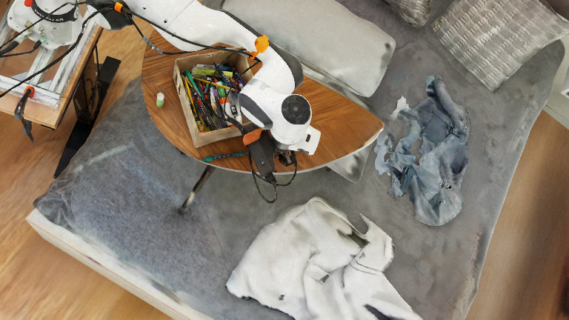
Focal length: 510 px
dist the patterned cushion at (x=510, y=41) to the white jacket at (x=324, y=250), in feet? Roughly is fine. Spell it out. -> four feet
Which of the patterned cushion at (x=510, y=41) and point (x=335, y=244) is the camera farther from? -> the patterned cushion at (x=510, y=41)
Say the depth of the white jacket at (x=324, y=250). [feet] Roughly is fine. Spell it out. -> six feet
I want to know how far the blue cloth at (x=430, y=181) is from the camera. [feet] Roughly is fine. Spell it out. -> seven feet
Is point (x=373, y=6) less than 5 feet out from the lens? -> no
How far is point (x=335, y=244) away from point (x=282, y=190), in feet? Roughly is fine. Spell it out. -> one foot
